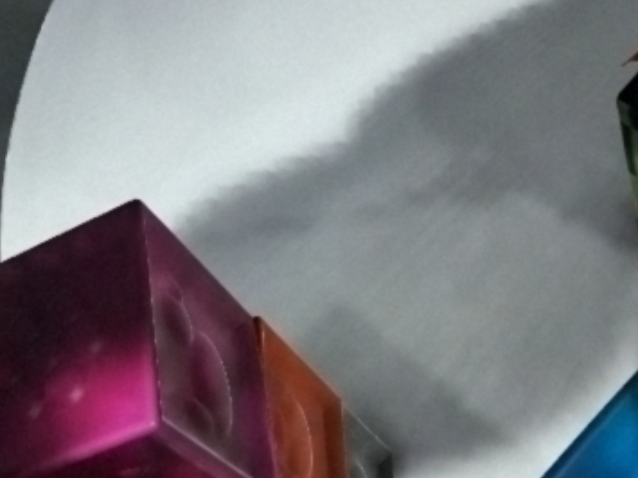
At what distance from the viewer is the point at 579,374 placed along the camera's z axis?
0.27 metres

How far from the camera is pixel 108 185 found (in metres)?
0.42

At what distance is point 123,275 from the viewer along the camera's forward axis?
0.15 meters

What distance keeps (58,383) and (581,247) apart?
0.694ft

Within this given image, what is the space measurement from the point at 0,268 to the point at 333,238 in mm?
193

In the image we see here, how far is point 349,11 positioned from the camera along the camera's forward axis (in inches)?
16.55

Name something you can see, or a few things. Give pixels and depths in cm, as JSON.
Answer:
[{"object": "magenta block", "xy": [112, 412], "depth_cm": 13.4}]

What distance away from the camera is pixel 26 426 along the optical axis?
0.460 feet

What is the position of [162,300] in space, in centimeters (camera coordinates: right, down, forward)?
(-3.2, 1.3, 15.6)

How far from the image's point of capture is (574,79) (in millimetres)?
337

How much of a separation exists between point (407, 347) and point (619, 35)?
16.1 cm

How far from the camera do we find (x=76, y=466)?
138mm

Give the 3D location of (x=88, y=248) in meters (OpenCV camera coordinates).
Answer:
(-0.049, 0.002, 0.159)

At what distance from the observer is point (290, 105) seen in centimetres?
39.9
